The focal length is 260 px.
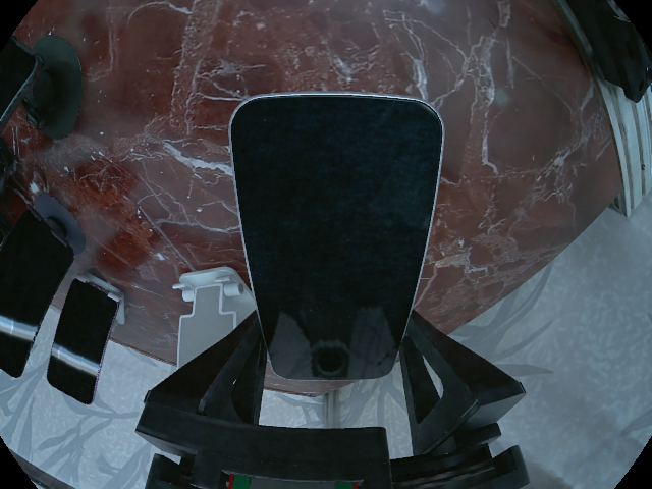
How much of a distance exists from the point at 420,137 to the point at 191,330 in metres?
0.23

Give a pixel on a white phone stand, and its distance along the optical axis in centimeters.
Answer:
(118,297), 23.0 centimeters

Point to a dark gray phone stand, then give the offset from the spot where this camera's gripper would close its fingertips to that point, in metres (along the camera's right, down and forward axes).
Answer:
(65,115), offset (-0.194, -0.133, -0.029)

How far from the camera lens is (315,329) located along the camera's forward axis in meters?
0.12

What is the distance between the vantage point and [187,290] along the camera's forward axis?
0.23 m

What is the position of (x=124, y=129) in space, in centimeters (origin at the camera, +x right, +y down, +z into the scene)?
(-13.4, -7.7, 12.6)

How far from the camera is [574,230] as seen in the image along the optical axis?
0.642 feet

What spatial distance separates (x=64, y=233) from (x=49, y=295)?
0.08m

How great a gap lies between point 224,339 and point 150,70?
0.15m

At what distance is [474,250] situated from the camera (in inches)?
8.33

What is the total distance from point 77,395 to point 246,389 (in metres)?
0.29

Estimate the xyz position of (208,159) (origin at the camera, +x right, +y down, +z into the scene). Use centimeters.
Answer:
(-7.5, -5.4, 14.9)

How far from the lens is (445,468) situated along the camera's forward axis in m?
0.07

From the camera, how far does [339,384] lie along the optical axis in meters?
0.47

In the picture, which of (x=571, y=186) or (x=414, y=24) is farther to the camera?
(x=571, y=186)

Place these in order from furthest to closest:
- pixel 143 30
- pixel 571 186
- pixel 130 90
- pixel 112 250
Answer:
pixel 112 250 > pixel 571 186 > pixel 130 90 > pixel 143 30

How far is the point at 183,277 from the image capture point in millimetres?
218

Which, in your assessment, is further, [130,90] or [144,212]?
[144,212]

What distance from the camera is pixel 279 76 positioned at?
0.384ft

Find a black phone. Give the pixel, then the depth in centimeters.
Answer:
(75,339), 18.8 centimeters
